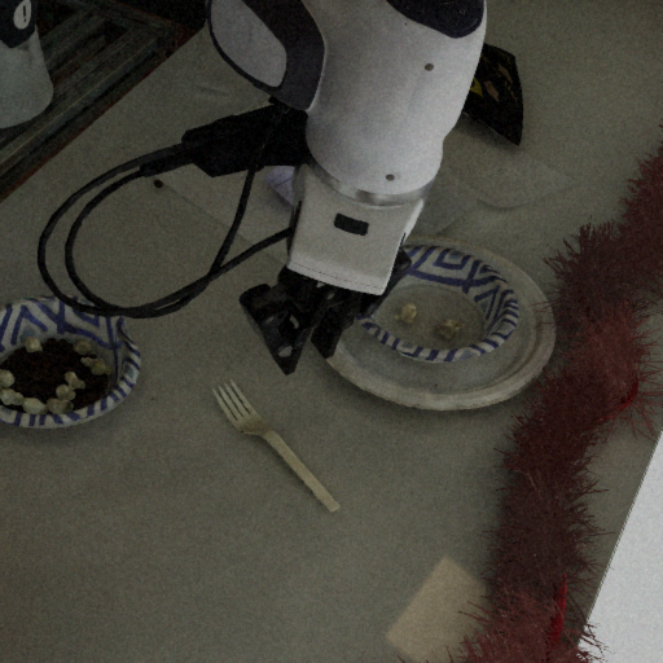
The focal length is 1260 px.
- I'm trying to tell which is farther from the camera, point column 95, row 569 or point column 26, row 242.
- Point column 26, row 242.
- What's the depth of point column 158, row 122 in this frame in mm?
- About 1336 millimetres.
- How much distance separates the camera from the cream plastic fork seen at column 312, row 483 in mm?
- About 995 millimetres.
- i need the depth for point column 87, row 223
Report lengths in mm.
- About 1207 millimetres.
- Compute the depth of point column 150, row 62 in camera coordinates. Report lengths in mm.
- About 1511 millimetres.
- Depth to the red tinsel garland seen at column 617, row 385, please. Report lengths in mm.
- About 1052 millimetres.
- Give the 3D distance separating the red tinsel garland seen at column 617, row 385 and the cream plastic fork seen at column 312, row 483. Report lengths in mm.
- About 270 millimetres.
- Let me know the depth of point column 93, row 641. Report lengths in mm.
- About 883 millimetres.
